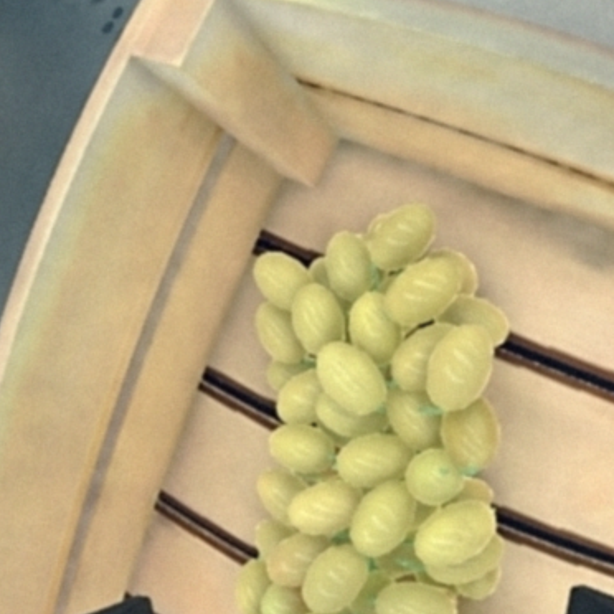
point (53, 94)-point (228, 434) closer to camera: point (228, 434)
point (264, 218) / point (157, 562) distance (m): 0.192
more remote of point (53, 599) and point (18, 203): point (18, 203)
